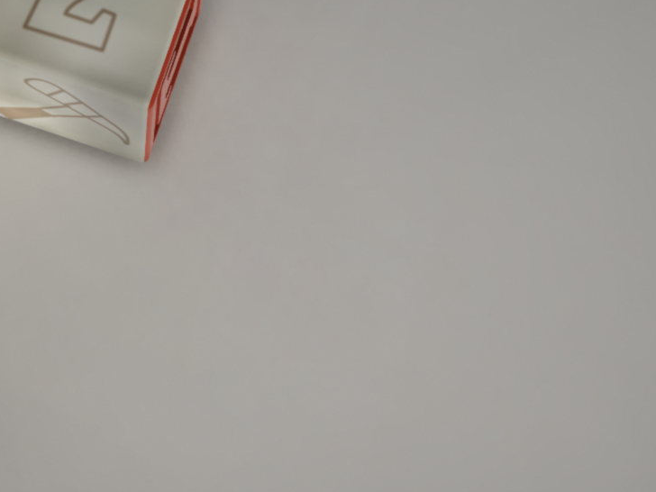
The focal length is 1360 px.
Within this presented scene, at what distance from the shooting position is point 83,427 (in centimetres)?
21.4

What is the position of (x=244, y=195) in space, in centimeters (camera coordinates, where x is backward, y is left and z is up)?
(-22.6, 1.4, 0.8)

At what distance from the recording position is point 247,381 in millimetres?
219

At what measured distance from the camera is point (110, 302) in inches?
8.61

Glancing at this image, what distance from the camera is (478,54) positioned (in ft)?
0.780

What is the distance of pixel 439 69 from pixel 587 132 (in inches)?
1.11

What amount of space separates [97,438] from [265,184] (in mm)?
50

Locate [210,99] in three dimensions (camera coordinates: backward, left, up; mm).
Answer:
(-228, 20, 25)

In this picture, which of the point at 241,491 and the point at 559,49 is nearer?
the point at 241,491

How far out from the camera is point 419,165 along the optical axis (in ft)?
0.760

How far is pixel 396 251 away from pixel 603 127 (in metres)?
0.044

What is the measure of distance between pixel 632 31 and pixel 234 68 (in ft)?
0.236

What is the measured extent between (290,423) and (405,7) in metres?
0.075

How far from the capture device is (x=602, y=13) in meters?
0.243

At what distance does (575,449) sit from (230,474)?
0.057 metres

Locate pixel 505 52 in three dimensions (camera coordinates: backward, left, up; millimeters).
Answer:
(-238, -31, 34)

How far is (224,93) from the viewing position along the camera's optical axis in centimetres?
22.9

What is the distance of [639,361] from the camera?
23.0 centimetres

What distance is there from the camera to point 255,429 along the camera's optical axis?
218 mm
